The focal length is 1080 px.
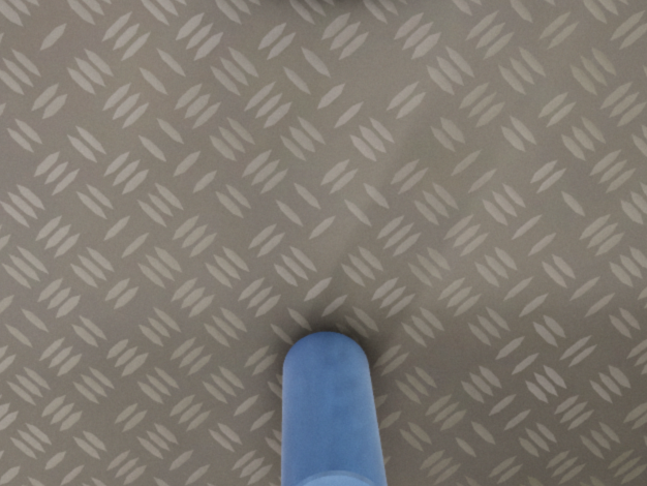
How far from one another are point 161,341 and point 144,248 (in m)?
0.018

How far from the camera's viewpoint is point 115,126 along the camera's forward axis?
0.610 feet

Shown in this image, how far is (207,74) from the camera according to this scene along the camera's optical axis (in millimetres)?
184

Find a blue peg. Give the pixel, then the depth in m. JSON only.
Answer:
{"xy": [328, 384], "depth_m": 0.178}

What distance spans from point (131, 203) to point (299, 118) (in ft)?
0.109

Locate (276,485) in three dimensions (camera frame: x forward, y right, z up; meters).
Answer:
(0.210, -0.009, -0.047)

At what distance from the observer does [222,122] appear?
18.6 centimetres

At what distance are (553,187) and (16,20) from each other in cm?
9.6

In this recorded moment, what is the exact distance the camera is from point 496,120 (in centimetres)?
18.8

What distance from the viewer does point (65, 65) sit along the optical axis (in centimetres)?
18.2

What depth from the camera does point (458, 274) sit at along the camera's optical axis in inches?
7.74

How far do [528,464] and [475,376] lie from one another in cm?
2.2

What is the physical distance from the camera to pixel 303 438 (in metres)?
0.163

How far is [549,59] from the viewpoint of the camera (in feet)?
0.605

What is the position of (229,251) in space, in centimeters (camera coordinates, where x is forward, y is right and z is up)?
(19.4, -1.7, -0.2)
